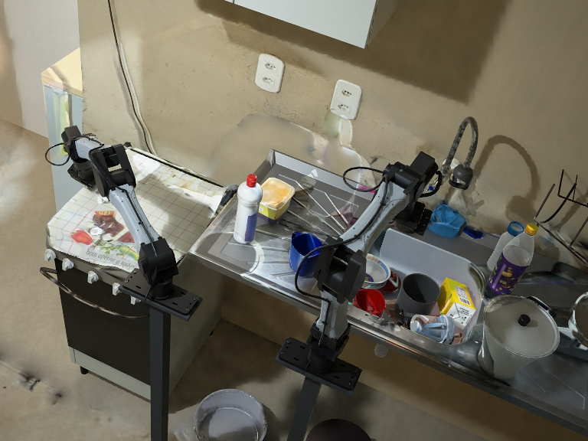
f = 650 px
**Question:** Is the lidded pot @ x=519, y=314 more in the foreground than the spot at x=267, y=159?
A: Yes
B: No
**Answer:** A

**Question:** How far off is the dark grey tap @ x=459, y=177 from whoever took this picture?
A: 5.60 m
B: 2.56 m
C: 1.73 m
D: 3.79 m
**Answer:** C

**Question:** Report the point-to-point distance between the lidded pot @ x=519, y=314 and the dark grey tap @ x=459, y=177.
A: 0.18 m
B: 0.38 m
**Answer:** B

**Question:** Taking 3 m as the threshold, is the purple label juice bottle @ x=523, y=247 beyond it from the camera?
A: No
B: Yes
**Answer:** A

**Question:** Camera distance of the spot at x=87, y=325?
A: 1.17 m
B: 2.30 m
**Answer:** B

**Question:** The spot at x=98, y=212: less than 3 m from camera?
A: Yes
B: No
**Answer:** A

